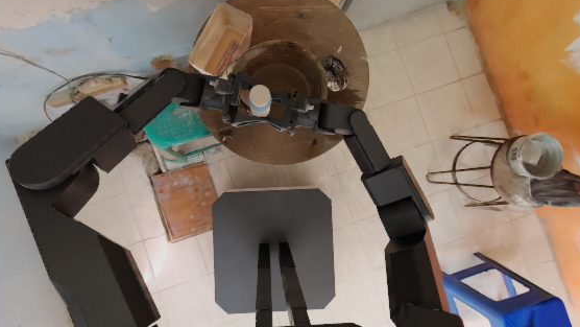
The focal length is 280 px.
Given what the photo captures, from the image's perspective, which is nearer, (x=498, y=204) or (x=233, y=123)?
(x=233, y=123)

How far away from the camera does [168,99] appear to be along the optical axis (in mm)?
535

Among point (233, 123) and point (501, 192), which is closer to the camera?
point (233, 123)

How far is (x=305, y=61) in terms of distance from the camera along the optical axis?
2.594 ft

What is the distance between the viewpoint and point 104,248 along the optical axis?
1.290 feet

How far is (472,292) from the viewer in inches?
57.19

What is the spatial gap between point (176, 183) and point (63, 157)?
1249 millimetres

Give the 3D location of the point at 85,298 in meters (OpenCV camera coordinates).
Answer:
(-0.278, 0.182, 0.363)

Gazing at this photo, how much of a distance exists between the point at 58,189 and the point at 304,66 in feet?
2.130

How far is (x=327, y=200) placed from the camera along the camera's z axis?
1436 millimetres

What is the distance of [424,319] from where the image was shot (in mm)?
426

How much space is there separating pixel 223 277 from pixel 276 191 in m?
0.502

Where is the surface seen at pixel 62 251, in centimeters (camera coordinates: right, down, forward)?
(-32.2, 12.3, 37.5)

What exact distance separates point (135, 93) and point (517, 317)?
5.469 ft

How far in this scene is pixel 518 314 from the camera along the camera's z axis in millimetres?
1266

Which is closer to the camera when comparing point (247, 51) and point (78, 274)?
point (78, 274)

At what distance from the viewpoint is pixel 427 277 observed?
50.2cm

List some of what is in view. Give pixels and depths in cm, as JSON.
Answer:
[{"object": "cream rectangular tub", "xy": [221, 28], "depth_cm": 85.9}, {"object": "orange brown board", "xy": [185, 193], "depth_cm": 160.6}, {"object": "blue stool", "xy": [540, 319], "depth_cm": 127.4}, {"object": "dark pointed bag", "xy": [554, 186], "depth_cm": 124.5}, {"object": "round stool", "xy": [509, 186], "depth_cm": 131.3}]
